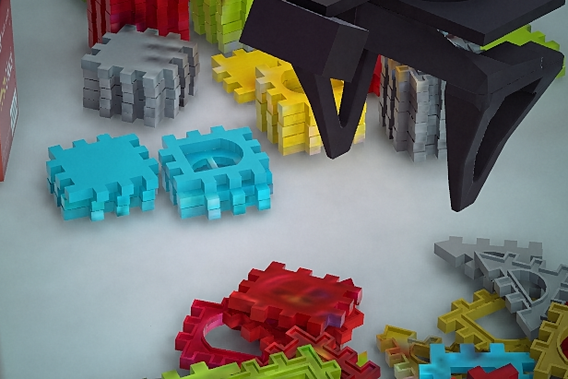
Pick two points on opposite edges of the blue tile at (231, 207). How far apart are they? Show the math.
Actual span ~ 4.7 cm
Edges: (179, 215), (271, 201)
Span in the image = sqrt((271 - 179)**2 + (215 - 201)**2) = 93 px
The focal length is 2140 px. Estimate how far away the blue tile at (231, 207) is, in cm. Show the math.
Distance = focal length * actual span / span in the image = 2140 * 4.7 / 93 = 108.2 cm
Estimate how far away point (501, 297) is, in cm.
100.6
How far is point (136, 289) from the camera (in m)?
1.022
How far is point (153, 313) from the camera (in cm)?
100.6
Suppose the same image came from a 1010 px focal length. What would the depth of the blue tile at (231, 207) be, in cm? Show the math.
Distance = focal length * actual span / span in the image = 1010 * 4.7 / 93 = 51.0 cm
